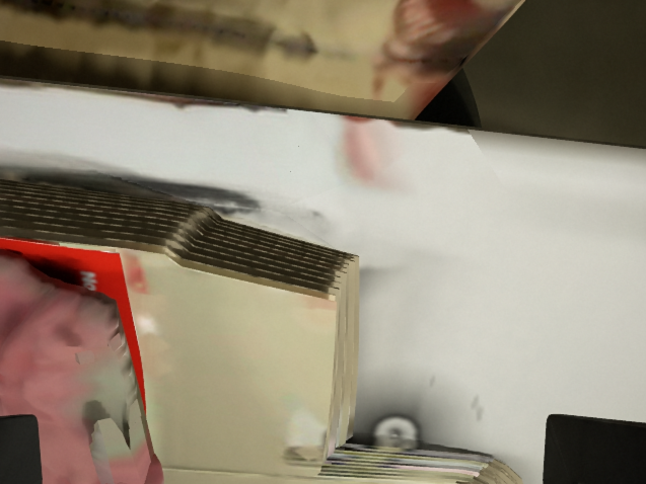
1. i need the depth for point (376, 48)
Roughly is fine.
Point (376, 48) sits 27 cm from the camera.
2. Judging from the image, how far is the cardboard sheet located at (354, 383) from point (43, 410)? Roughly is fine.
The Euclidean distance from the cardboard sheet located at (354, 383) to point (43, 410) measures 11 cm.
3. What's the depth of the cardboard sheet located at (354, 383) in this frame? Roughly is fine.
Looking through the camera, the cardboard sheet located at (354, 383) is about 25 cm away.
